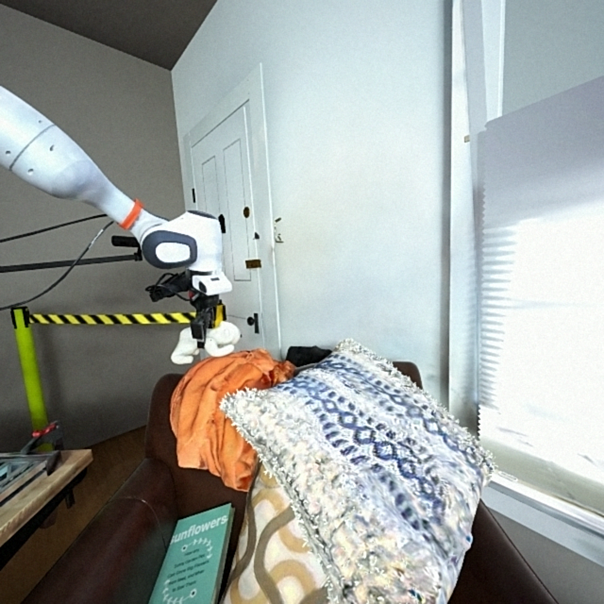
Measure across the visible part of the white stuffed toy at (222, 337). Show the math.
Physical size ≈ 9.7 cm
Edge pixels: (220, 356), (225, 322)
Apparent size = sqrt((225 - 220)^2 + (356 - 322)^2) = 34 px
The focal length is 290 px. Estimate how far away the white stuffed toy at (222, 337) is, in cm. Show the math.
Distance from the camera = focal length * physical size / apparent size = 290 * 9.7 / 34 = 82.7 cm
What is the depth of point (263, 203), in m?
1.579
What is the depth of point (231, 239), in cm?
189.9
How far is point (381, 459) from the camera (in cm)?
53.1
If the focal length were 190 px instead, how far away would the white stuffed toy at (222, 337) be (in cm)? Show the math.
Distance from the camera = focal length * physical size / apparent size = 190 * 9.7 / 34 = 54.2 cm
